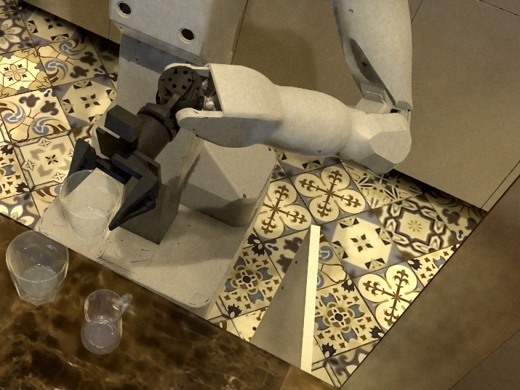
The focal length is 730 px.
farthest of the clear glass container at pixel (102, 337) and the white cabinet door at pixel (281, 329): the white cabinet door
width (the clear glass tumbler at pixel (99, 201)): 3 in
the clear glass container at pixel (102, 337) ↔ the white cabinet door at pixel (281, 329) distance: 25 in
